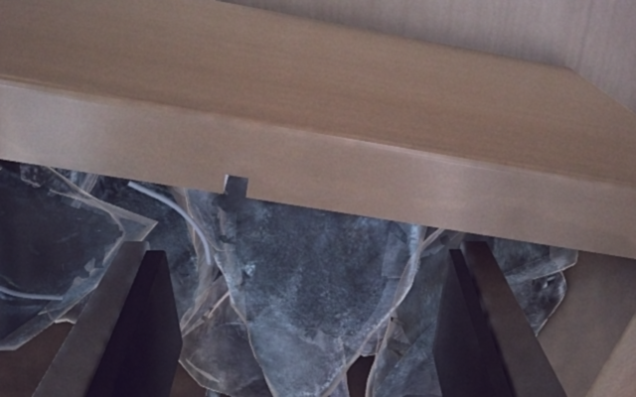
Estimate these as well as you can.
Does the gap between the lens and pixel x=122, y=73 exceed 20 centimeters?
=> No.
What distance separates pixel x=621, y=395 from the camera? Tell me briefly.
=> Estimated at 10.2 centimeters.
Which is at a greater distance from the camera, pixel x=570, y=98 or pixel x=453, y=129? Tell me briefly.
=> Pixel x=570, y=98 is deeper.
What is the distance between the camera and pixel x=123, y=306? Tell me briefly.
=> 8.0 centimeters or so.
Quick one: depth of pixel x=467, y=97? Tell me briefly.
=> Approximately 10.5 centimeters.
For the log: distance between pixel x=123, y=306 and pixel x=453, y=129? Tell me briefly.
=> ~5.6 centimeters
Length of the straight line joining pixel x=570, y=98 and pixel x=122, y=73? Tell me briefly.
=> Straight line: 9.0 centimeters.
